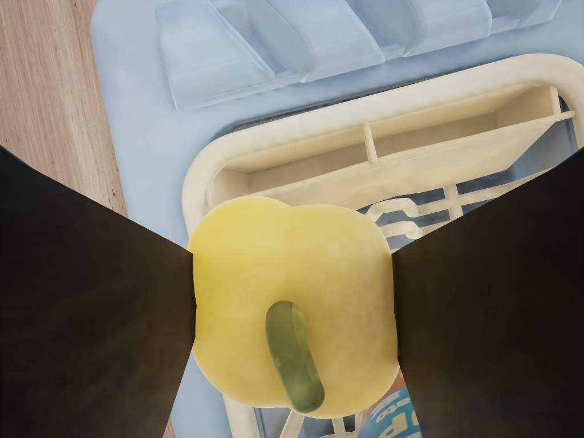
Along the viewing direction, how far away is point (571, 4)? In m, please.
0.138
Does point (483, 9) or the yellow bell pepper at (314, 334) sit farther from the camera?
point (483, 9)
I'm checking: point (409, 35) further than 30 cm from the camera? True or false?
False.
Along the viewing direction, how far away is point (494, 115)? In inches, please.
6.9
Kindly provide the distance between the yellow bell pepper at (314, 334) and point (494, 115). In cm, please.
12.6
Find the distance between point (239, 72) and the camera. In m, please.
0.141
